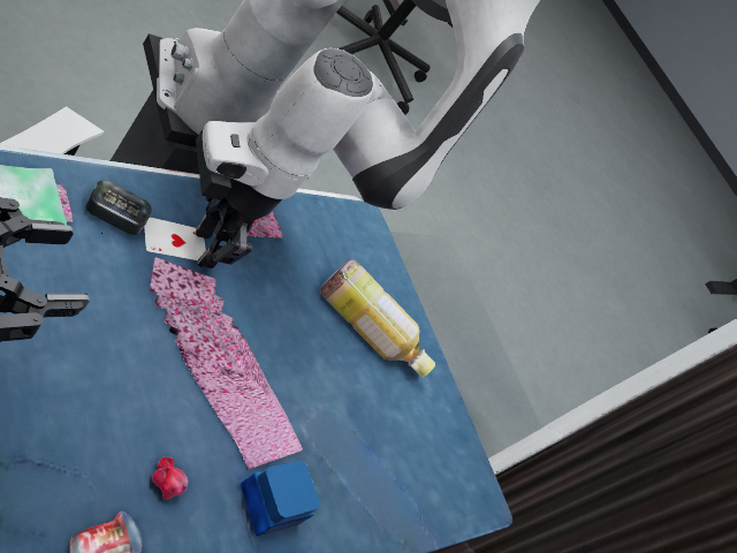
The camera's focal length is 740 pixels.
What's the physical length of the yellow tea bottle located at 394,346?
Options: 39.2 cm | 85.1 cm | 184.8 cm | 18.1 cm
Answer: 18.1 cm
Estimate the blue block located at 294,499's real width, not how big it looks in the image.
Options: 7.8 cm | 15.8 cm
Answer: 7.8 cm
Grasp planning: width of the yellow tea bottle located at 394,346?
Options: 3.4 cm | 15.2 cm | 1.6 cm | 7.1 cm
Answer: 7.1 cm
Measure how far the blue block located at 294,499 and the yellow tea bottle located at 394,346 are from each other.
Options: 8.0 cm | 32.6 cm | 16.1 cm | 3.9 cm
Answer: 32.6 cm
